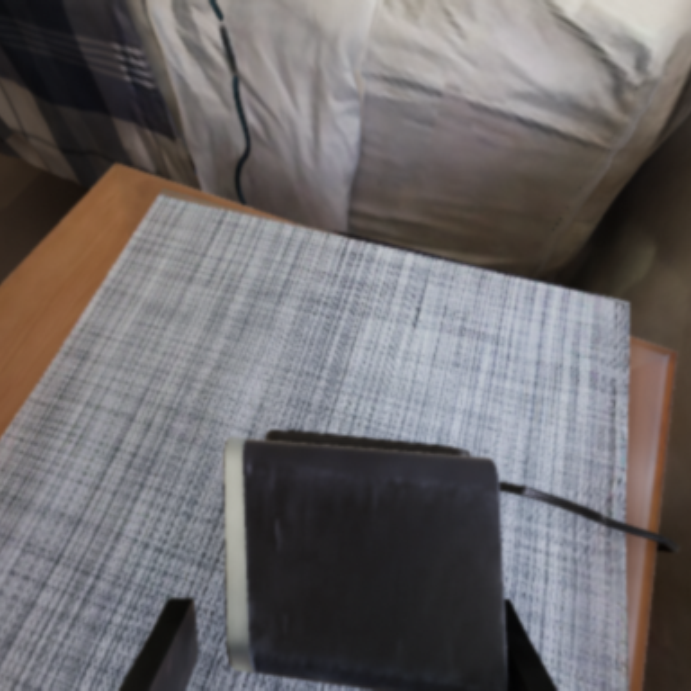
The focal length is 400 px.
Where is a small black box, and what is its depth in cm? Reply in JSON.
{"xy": [393, 569], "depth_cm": 10.7}
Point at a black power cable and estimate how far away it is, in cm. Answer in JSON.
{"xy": [508, 488], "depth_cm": 17.4}
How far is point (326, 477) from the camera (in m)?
0.118
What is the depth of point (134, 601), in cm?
19.2
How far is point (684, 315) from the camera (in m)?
0.397
